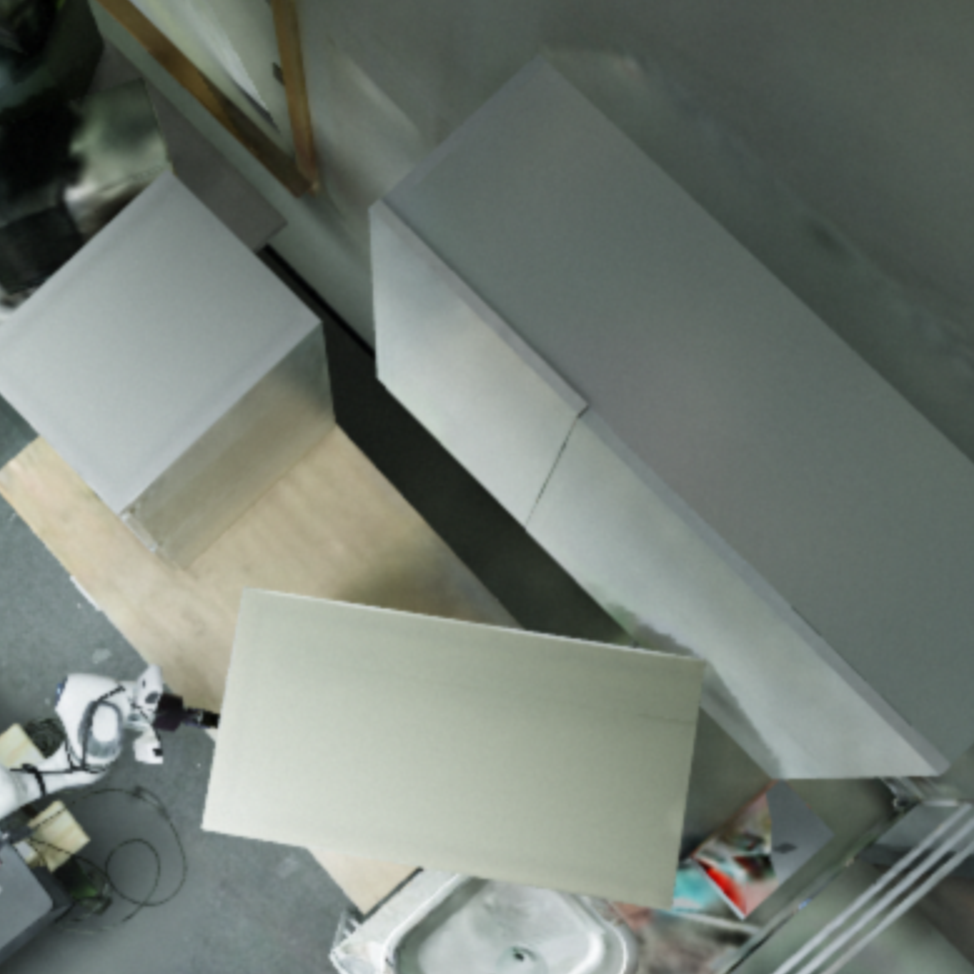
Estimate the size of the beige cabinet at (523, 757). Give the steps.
Actual span ≈ 71.3 cm
Opposite edges: (223, 707), (688, 785)
Apparent span = √((688 - 223)² + (785 - 707)²) = 471 px
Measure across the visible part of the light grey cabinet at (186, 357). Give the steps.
Actual span ≈ 47.0 cm
Opposite edges: (71, 468), (275, 274)
Apparent span = √((275 - 71)² + (468 - 274)²) = 282 px
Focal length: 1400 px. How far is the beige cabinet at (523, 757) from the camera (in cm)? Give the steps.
Depth = focal length · actual span / apparent span = 1400 · 71.3 / 471 = 211.9 cm
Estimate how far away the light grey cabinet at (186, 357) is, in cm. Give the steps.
Depth = focal length · actual span / apparent span = 1400 · 47.0 / 282 = 233.3 cm
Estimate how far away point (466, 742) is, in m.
2.14
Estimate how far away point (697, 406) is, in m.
1.74
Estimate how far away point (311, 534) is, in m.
2.98
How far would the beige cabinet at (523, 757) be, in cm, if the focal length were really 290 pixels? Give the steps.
Depth = focal length · actual span / apparent span = 290 · 71.3 / 471 = 43.9 cm
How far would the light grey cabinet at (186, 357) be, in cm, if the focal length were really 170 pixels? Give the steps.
Depth = focal length · actual span / apparent span = 170 · 47.0 / 282 = 28.3 cm
